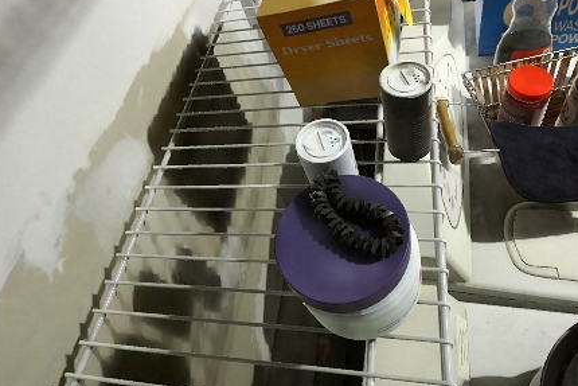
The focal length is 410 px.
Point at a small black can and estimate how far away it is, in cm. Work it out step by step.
Location: (407, 129)
Edge pixels: (383, 110), (432, 110)
Span in the image = 432 - 383 = 49 px
Real span ≈ 4.0 cm
Distance from the camera = focal length * real span / span in the image = 410 * 4.0 / 49 = 33.5 cm
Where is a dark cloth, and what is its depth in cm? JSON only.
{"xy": [570, 163], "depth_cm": 56.8}
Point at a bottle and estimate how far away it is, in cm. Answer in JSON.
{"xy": [535, 41], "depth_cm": 73.6}
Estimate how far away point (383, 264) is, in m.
0.24
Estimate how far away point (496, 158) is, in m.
0.71
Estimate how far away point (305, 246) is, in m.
0.26
